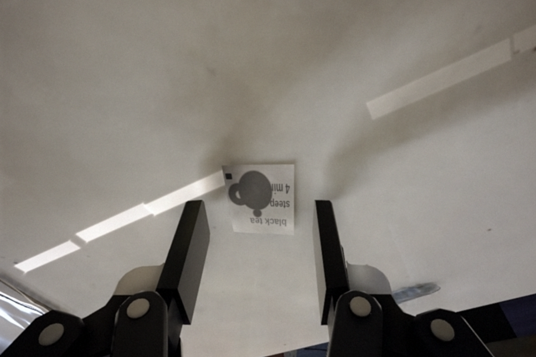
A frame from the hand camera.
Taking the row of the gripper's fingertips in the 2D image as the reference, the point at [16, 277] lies below it.
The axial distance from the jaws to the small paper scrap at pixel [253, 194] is 0.7 cm.
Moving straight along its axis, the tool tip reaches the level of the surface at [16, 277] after 0.8 cm.
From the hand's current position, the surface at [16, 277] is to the left.
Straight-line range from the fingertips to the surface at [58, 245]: 10.1 cm.
